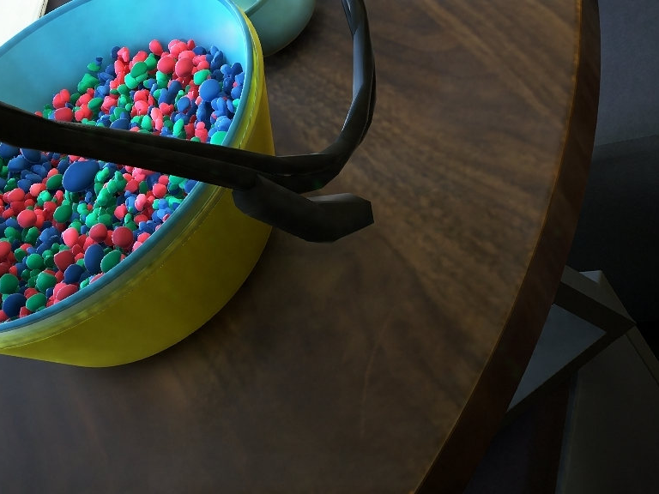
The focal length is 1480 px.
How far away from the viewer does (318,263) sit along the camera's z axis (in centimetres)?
56.5

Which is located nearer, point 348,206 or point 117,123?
point 348,206

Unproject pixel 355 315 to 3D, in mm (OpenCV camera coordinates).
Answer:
(10, 25, 540)

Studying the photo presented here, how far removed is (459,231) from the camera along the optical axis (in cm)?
53.9

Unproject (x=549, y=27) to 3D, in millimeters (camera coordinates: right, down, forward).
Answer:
(86, -86, 579)

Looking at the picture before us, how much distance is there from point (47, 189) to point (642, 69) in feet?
3.23

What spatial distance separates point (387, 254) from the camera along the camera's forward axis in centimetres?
55.0

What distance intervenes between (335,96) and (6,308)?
166 mm

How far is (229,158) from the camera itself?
0.33m

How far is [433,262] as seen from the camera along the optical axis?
536 mm

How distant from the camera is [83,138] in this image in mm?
279

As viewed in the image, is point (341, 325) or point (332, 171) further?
point (341, 325)

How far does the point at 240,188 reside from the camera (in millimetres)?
333

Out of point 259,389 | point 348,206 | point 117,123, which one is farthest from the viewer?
point 117,123

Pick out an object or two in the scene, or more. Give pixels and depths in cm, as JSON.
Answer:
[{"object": "yellow green bowl", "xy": [214, 273], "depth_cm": 54.2}]

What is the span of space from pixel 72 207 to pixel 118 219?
0.094 ft

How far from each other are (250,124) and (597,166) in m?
1.00

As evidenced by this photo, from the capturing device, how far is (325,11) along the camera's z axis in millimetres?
657
